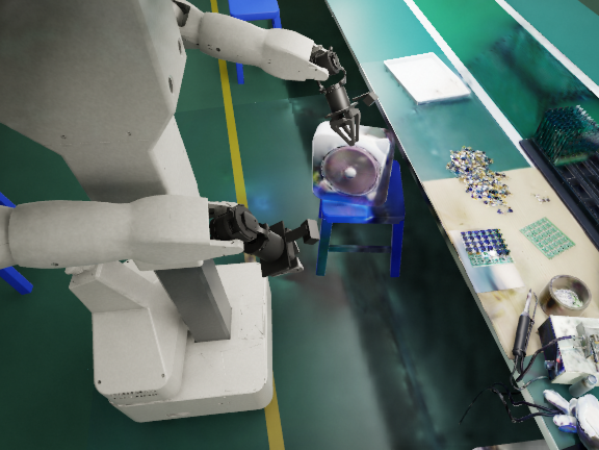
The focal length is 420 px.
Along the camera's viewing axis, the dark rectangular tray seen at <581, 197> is 113.6 cm out.
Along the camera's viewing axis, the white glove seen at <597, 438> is 72.6 cm out.
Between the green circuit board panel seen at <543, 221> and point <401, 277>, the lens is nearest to the green circuit board panel seen at <543, 221>.
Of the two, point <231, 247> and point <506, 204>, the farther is point <506, 204>.
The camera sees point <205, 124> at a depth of 261.4 cm.
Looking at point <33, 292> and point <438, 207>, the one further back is point <33, 292>.
